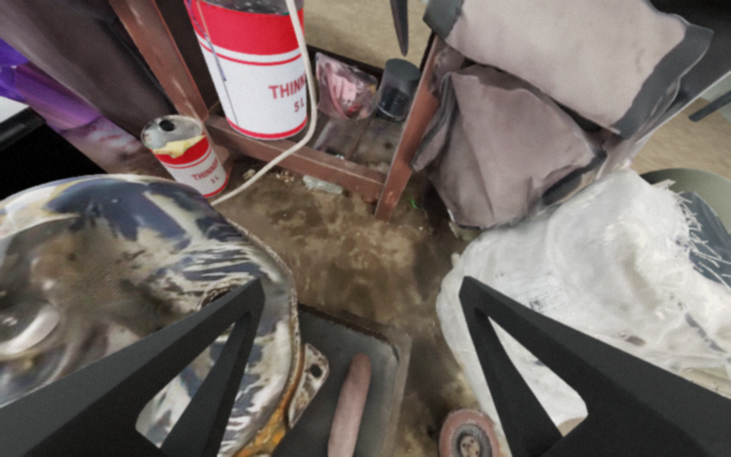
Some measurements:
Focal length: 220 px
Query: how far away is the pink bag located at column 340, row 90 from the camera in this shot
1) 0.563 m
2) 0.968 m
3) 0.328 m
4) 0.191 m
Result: 1
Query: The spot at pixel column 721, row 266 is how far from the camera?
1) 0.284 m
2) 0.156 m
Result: 1
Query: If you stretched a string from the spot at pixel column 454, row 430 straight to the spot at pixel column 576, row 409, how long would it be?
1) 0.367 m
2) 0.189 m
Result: 2
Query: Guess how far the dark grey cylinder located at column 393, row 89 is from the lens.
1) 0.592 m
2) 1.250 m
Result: 1
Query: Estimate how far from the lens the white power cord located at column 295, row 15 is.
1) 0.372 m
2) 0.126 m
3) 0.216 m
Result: 3
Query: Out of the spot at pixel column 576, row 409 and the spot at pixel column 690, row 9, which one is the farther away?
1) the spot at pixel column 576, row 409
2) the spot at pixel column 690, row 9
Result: 1
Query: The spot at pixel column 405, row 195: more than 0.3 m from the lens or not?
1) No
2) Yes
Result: 2
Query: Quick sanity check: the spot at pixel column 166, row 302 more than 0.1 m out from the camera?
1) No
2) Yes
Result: 2
